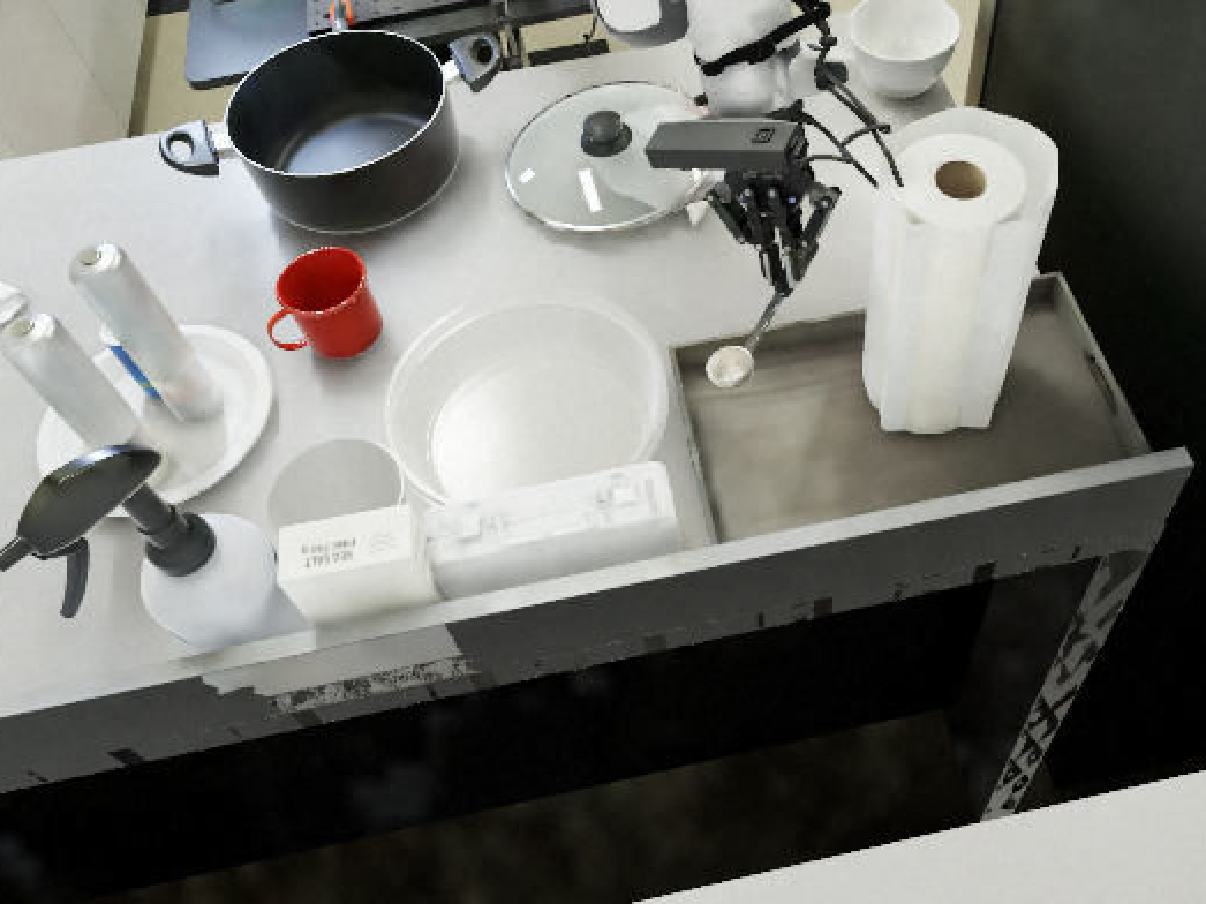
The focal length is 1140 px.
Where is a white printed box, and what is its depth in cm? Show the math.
Location: (351, 554)
Endpoints: (276, 583), (428, 551)
Span in the image = √((428 - 276)² + (583 - 551)²) = 155 px
Actual span ≈ 11.2 cm
Depth = focal length × actual span / span in the image = 1140 × 11.2 / 155 = 82.4 cm
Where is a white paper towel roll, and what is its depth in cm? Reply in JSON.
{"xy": [962, 194], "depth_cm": 92.0}
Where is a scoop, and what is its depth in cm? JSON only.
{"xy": [729, 363], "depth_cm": 102.0}
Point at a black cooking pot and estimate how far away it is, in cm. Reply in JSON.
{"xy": [344, 91], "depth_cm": 138.5}
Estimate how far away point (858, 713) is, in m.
1.689
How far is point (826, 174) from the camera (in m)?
1.299
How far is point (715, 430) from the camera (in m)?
1.096
